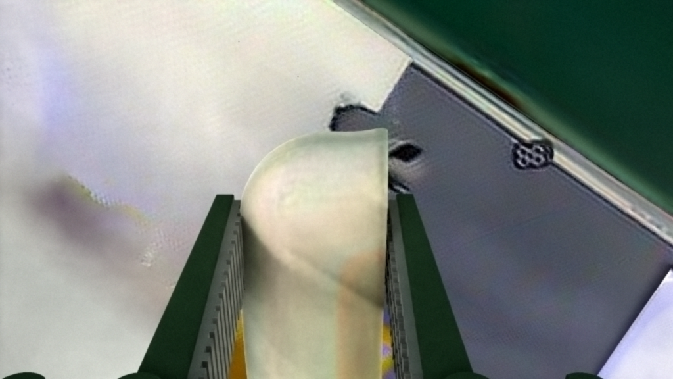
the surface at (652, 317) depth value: 0.37 m.
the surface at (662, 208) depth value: 0.35 m.
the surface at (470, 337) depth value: 0.38 m.
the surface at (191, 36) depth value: 0.31 m.
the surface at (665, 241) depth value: 0.35 m.
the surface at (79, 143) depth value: 0.33 m.
